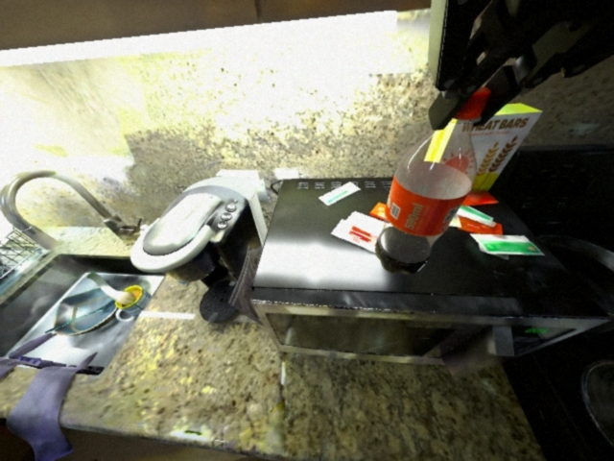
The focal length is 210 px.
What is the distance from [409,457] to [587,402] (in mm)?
328

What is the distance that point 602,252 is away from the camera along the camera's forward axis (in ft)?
1.56

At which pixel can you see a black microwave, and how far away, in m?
(332, 308), 0.294 m

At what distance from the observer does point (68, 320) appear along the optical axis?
741 millimetres

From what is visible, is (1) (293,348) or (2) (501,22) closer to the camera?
(2) (501,22)

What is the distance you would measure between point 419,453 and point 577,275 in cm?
58.0

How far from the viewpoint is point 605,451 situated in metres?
0.33

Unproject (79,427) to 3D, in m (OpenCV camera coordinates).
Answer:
(-0.499, 0.431, 0.453)

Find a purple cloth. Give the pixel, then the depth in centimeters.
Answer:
[53, 384], 49.9 centimeters

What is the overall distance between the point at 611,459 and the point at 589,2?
2.066ft

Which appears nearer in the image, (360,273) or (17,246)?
(360,273)

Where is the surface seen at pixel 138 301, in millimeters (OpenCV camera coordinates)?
(-580, 243, 712)

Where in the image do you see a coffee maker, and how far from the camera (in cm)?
(219,216), 43.9 cm

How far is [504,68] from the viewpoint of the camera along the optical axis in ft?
0.47

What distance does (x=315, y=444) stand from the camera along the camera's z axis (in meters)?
0.40

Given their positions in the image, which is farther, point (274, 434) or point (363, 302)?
point (274, 434)

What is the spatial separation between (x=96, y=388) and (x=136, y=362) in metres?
0.09

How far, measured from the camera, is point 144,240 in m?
0.39

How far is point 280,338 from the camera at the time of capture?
430 mm

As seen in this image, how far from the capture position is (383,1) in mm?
169
